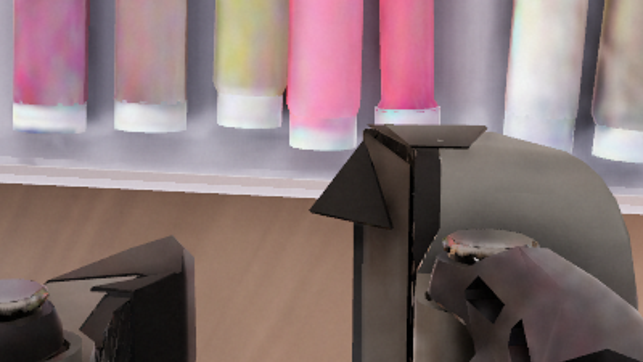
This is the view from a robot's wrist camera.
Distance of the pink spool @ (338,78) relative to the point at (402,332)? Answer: 0.079 m
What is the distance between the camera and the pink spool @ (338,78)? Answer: 0.168 m
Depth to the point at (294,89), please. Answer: 0.170 m
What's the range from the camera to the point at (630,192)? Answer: 0.182 m
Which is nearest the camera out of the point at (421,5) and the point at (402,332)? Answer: The point at (402,332)
